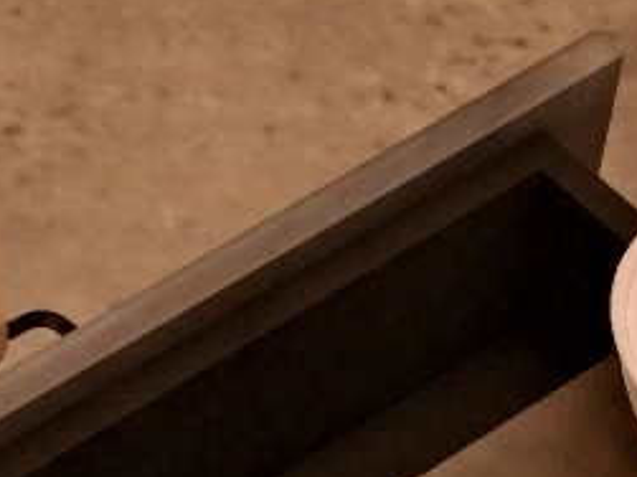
[request] Quick one: depth of point x=288, y=262? [m] Leave out the unit.
[reply] 1.51
[request] Point x=369, y=457 — depth? [m] Leave out the unit.
[reply] 1.58
[request] How far away from the viewer does point x=189, y=351 sit? [m] Leave out the unit.
[reply] 1.48
[request] Range to point x=480, y=341? [m] Leave out the unit.
[reply] 1.62
[request] Find the distance between point x=288, y=262 and point x=513, y=323. [m] Leave out the unit.
[reply] 0.16
[request] At what distance from the camera does point x=445, y=123 appear? [m] Leave out the unit.
[reply] 1.55
